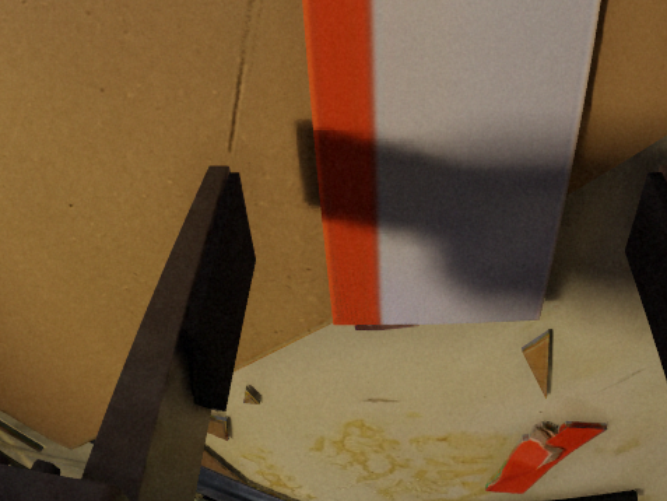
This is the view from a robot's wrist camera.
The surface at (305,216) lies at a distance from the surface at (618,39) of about 8.5 cm.
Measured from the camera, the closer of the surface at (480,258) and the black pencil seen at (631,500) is the surface at (480,258).
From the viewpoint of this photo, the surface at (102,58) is 13.6 cm away.
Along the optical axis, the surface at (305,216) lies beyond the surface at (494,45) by 4.0 cm.
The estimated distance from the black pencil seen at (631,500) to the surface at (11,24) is 30.3 cm.
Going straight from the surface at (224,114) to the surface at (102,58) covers 3.0 cm.
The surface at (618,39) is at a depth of 12.5 cm.
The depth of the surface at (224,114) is 14.5 cm.
